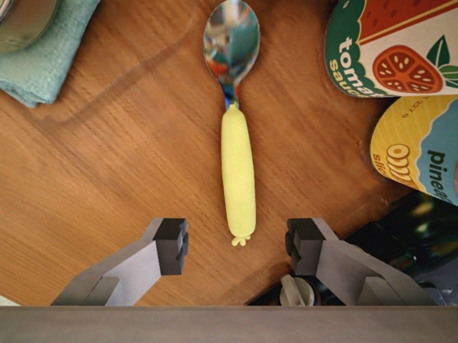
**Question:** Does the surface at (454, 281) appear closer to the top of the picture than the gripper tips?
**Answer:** No.

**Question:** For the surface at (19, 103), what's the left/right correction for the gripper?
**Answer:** Left 5.1 in.

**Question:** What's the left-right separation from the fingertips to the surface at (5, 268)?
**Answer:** Left 7.0 in.

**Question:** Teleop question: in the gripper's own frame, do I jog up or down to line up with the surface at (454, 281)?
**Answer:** Down.

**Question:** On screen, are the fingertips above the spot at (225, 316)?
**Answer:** Yes.

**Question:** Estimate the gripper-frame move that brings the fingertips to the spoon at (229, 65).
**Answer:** Left 0.1 in, up 3.0 in and forward 2.0 in.

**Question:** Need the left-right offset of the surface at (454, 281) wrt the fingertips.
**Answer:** Right 5.8 in.

